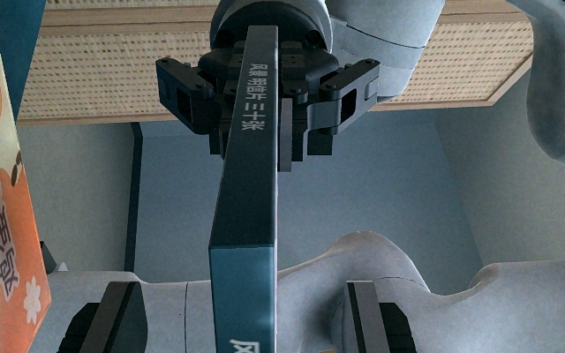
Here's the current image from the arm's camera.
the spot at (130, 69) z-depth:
1.326 m
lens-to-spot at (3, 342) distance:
0.234 m
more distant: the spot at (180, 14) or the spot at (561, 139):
the spot at (180, 14)
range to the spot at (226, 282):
0.101 m
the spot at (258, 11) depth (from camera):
0.332 m
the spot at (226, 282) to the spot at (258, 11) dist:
0.260 m
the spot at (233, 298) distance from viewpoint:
0.103 m
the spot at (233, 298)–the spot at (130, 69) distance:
1.304 m
